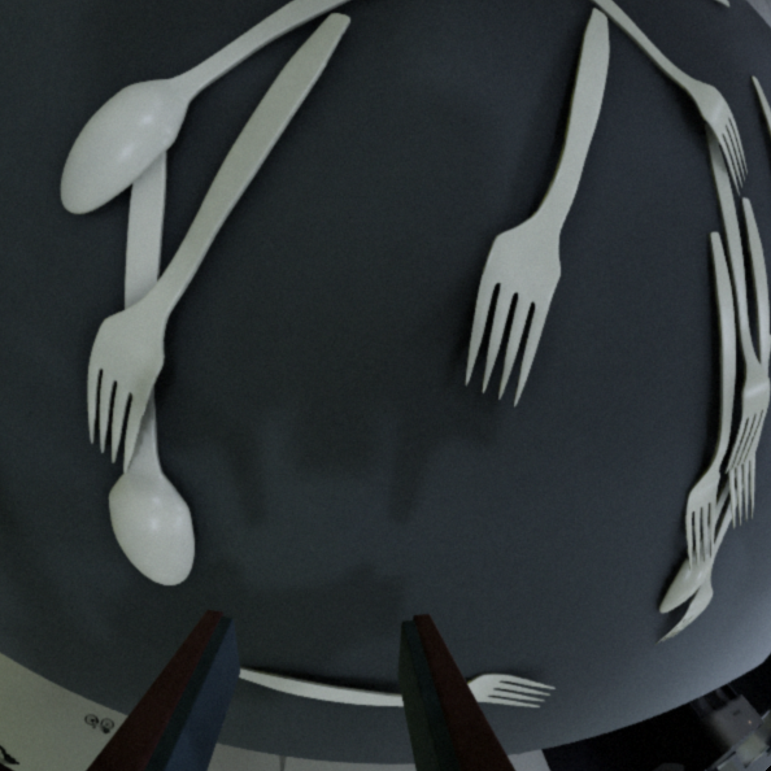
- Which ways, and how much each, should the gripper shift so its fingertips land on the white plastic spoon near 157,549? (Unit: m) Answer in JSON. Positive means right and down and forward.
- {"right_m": -0.058, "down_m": -0.009, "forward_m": 0.035}
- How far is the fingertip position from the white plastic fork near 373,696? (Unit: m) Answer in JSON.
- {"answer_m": 0.105}
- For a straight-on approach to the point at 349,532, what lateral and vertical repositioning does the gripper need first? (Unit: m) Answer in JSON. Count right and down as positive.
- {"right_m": 0.009, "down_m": -0.014}
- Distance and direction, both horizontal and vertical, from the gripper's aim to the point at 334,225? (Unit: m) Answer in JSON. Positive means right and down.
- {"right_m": 0.004, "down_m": -0.114}
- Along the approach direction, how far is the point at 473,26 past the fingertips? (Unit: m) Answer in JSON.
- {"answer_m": 0.011}
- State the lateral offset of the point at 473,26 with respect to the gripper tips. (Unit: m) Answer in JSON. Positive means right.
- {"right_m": 0.052}
